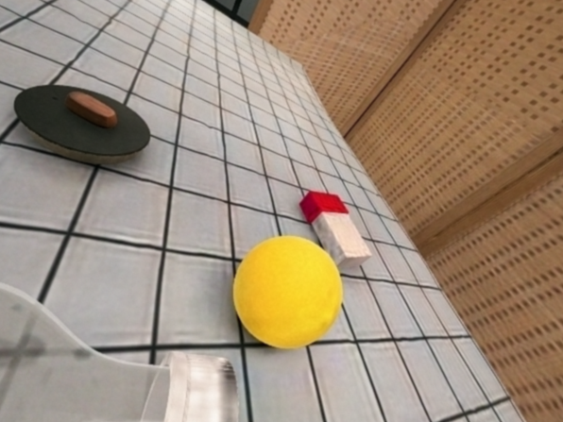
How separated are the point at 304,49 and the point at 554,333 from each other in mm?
861

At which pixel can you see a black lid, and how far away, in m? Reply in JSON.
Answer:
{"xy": [122, 139], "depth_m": 0.149}

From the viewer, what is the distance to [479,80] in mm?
563

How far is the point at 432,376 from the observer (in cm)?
16.7

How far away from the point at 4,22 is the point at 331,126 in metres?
0.393

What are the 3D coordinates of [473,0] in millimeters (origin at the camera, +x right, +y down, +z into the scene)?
(470, -512, 630)

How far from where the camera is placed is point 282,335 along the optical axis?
98 mm

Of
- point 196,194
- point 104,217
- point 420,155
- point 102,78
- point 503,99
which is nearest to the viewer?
point 104,217

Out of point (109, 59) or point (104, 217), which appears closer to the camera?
point (104, 217)

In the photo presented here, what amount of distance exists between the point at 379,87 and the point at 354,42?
0.483 feet

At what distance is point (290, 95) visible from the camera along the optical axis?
0.447m

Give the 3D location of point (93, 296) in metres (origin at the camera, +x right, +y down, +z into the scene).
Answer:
(-0.074, 0.034, 0.101)

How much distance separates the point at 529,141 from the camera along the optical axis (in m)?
0.456

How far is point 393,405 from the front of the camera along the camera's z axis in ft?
0.446

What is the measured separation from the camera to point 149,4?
1.245ft

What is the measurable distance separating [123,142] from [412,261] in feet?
0.898

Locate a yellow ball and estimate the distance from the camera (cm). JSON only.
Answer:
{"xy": [298, 295], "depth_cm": 9.6}

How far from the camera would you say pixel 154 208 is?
0.474 ft

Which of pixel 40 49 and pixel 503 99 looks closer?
pixel 40 49
